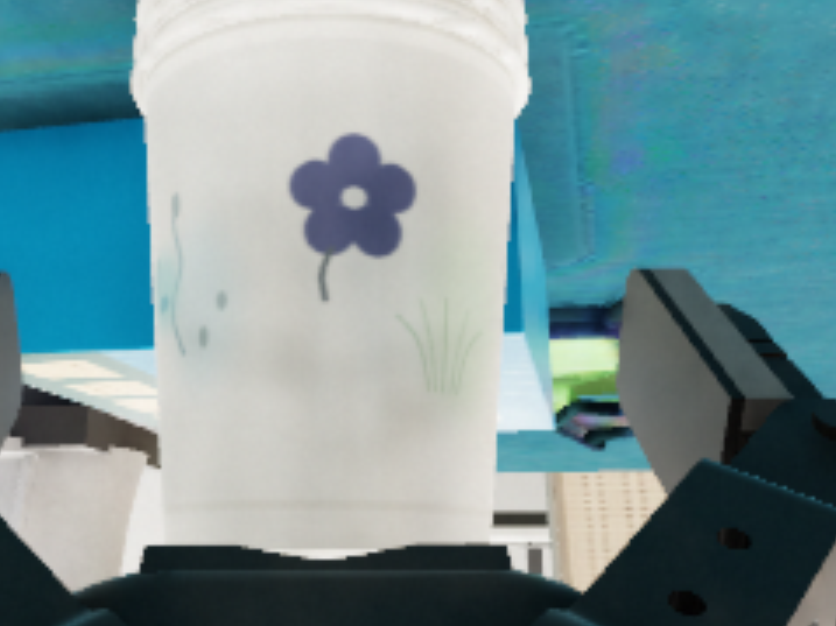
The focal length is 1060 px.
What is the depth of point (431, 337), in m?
0.157
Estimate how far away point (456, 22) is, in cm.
16.9
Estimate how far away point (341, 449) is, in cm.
14.9
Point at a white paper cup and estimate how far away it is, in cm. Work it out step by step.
Pixel: (292, 166)
Endpoints: (150, 272), (506, 272)
Size in pixels = 506 - 150 = 356 px
Real size: about 5.8 cm
Depth = focal length * real size / size in pixels = 1060 * 5.8 / 356 = 17.3 cm
